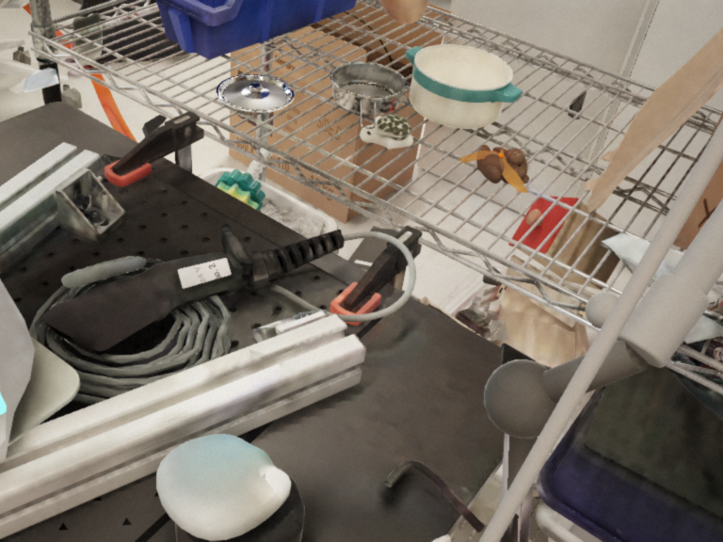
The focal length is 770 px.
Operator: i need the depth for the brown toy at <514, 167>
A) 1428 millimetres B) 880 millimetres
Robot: B
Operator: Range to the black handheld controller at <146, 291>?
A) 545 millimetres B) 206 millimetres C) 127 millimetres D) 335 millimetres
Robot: A
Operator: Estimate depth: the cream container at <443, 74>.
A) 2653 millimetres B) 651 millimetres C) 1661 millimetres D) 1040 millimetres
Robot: D
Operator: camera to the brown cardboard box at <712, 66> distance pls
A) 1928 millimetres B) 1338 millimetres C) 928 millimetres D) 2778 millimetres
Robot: C
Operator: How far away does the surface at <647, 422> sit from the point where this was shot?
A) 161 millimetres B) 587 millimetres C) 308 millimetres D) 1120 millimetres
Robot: D
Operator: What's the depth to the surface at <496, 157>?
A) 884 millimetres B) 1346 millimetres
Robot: A
